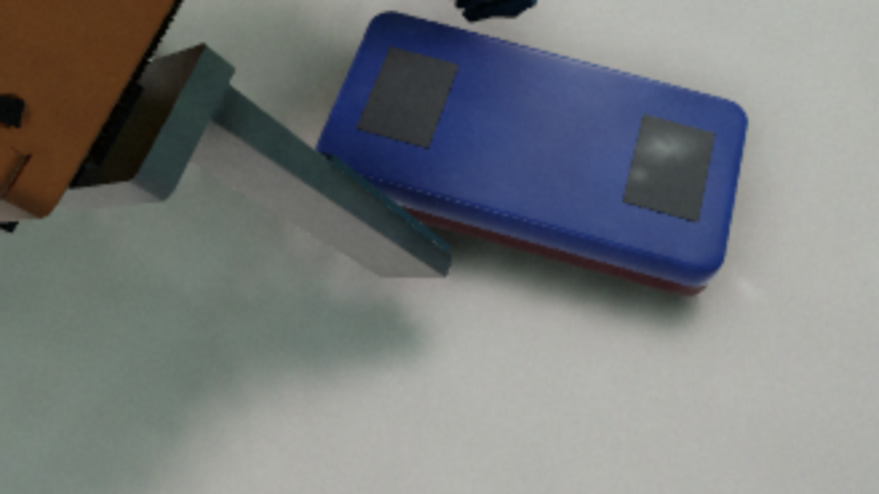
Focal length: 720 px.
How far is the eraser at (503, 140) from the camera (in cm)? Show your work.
True size: about 11.1 cm
Edges: (337, 94), (734, 206)
Size in the image = sqrt((734 - 337)^2 + (206 - 94)^2) = 412 px
Depth = focal length * true size / size in the image = 720 * 11.1 / 412 = 19.4 cm
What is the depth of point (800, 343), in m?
0.201
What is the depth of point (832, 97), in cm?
23.3
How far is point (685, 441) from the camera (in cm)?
19.0
